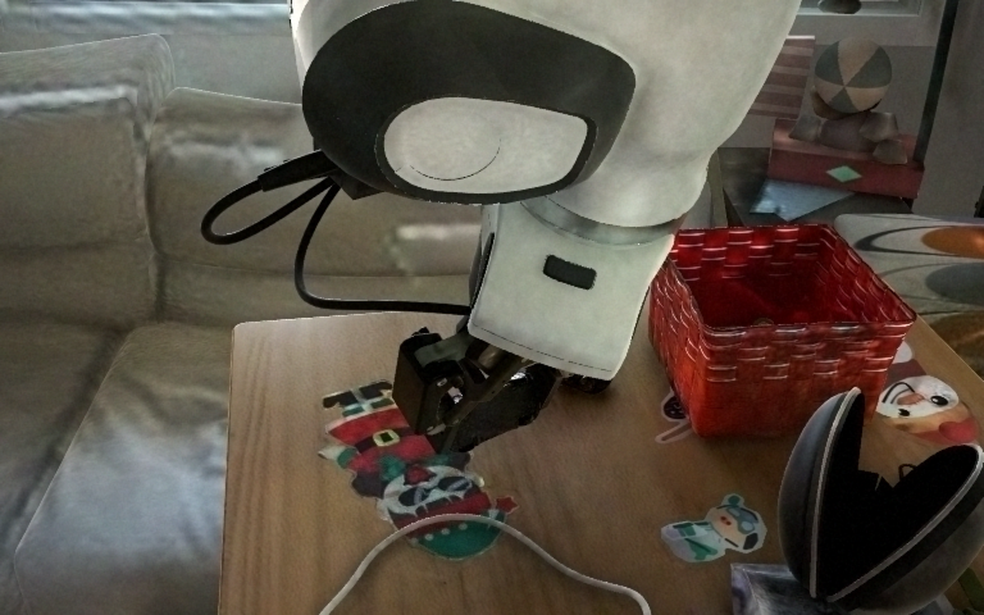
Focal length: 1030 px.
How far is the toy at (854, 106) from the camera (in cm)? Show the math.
Actual size ≈ 22.6 cm
Opposite edges: (843, 39), (862, 152)
Size in the image = √((862 − 843)² + (152 − 39)²) = 115 px
Depth = focal length × actual size ÷ size in the image = 1030 × 22.6 ÷ 115 = 202.4 cm
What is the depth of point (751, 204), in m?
1.977
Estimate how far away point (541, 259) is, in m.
0.415
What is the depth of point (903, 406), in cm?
68.0
